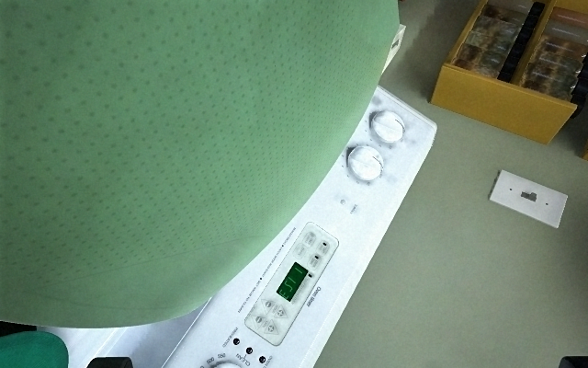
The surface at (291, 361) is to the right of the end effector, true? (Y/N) N
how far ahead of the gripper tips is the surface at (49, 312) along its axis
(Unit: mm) 19 mm
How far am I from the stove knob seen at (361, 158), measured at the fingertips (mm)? 447 mm
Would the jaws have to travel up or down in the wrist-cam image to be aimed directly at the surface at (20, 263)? up
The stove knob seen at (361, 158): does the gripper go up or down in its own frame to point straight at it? down
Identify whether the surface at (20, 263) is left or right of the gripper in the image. left
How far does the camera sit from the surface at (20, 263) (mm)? 90 mm
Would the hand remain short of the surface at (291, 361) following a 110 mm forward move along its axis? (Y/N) Y
